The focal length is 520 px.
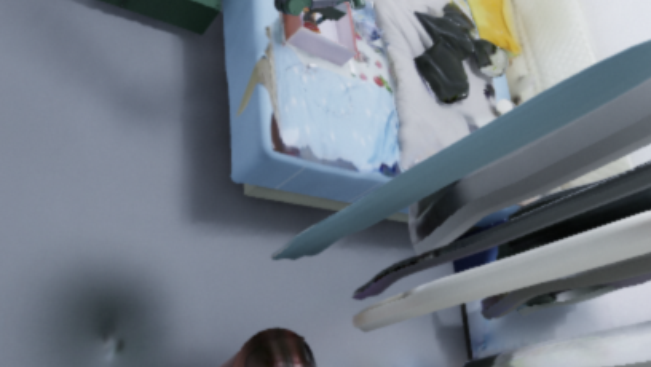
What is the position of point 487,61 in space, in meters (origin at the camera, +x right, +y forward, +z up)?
(0.925, 2.961, 0.692)

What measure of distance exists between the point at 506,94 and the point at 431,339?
1.678 metres

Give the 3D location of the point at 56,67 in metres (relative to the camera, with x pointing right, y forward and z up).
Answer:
(-1.048, 2.093, 0.450)

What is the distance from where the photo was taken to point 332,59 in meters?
2.378

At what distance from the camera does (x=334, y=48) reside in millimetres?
2310

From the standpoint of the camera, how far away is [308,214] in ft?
8.494

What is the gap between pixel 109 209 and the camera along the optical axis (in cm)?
199.3

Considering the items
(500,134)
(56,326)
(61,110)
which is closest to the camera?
(500,134)

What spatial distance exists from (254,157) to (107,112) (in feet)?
2.118

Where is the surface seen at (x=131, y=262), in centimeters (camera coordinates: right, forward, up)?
(-72.6, 196.4, -29.8)

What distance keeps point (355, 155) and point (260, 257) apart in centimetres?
61.9

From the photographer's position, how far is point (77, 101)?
6.857ft

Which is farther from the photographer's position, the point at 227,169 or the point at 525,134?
the point at 227,169

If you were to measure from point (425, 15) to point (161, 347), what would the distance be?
84.48 inches

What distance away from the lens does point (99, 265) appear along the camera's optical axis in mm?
1891

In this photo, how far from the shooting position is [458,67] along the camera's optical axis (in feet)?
9.344

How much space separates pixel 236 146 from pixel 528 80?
83.66 inches

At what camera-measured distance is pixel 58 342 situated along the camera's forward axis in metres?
1.715

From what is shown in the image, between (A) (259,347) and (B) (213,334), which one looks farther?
(B) (213,334)

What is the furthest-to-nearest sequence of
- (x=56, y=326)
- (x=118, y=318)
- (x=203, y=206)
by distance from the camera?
(x=203, y=206) → (x=118, y=318) → (x=56, y=326)

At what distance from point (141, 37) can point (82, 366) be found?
56.13 inches

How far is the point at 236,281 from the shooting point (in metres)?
2.199

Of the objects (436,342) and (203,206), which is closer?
(203,206)
